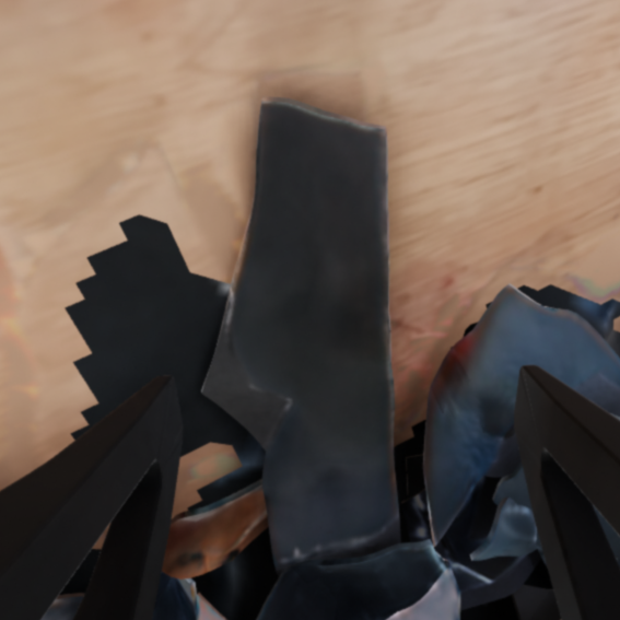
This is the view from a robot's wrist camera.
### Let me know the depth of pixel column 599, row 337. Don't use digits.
One hundred fifty-one millimetres.

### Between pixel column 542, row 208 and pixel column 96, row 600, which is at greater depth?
Pixel column 542, row 208.

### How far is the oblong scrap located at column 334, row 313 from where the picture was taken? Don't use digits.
One hundred thirty-five millimetres.

